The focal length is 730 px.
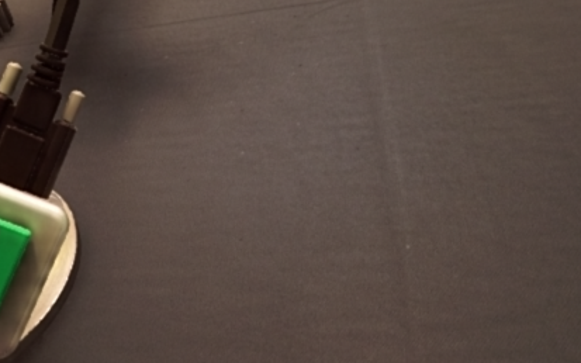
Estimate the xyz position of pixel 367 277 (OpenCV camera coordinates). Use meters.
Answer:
(0.033, 0.042, 0.337)

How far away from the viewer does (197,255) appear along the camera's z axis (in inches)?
14.11

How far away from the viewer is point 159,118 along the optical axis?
1.441 feet

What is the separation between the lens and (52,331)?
33.7cm

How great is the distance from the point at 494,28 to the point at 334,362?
0.25 meters

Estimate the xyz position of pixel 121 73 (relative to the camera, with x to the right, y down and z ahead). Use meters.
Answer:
(-0.116, -0.073, 0.481)

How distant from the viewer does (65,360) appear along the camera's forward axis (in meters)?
0.33

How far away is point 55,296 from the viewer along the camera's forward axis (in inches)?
13.43

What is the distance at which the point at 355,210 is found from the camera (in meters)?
0.37

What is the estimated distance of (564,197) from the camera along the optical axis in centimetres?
35.5

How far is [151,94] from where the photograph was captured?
0.46 metres

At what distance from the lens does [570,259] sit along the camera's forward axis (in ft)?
1.08

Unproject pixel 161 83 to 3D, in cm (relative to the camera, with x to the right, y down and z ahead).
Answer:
(-8.6, -6.4, 46.6)

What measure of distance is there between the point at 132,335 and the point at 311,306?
0.08 metres
